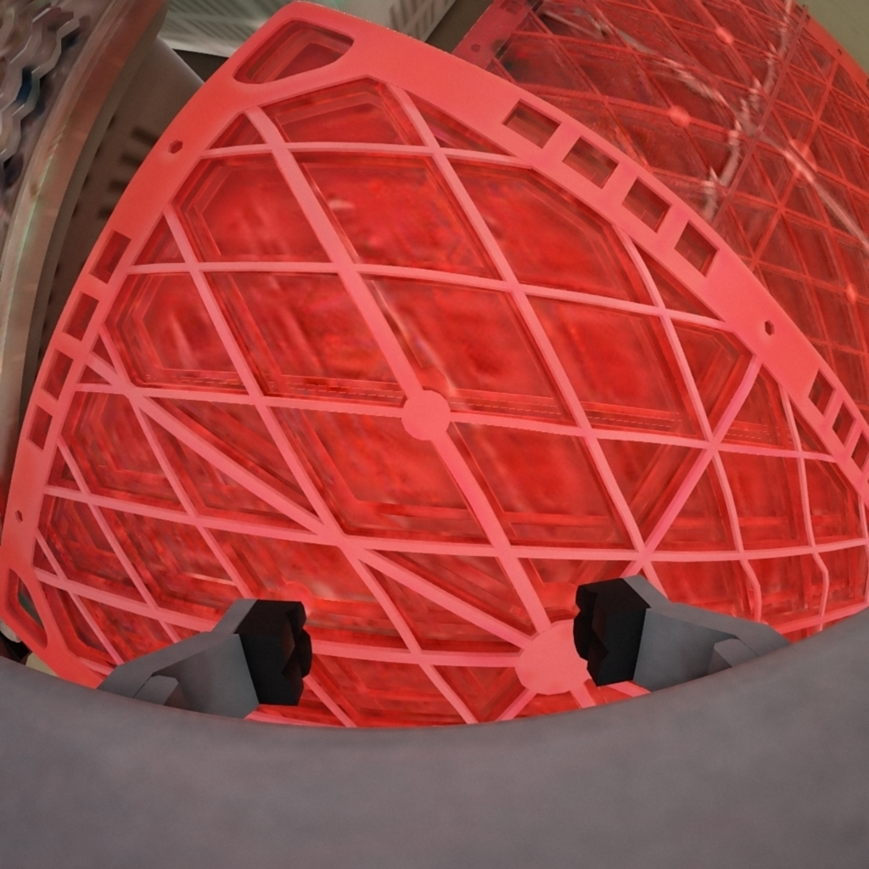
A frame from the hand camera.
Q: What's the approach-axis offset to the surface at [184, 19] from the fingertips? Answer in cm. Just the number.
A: 14.3
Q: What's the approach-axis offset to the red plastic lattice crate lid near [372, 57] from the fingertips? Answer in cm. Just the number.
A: 3.3
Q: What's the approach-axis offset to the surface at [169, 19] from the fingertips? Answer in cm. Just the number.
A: 14.8
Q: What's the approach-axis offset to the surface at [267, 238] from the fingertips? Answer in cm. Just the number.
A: 5.7
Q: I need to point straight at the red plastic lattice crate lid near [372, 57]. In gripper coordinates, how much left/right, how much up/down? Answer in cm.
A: 2.0 left, 15.8 up
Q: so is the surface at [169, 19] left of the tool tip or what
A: Yes
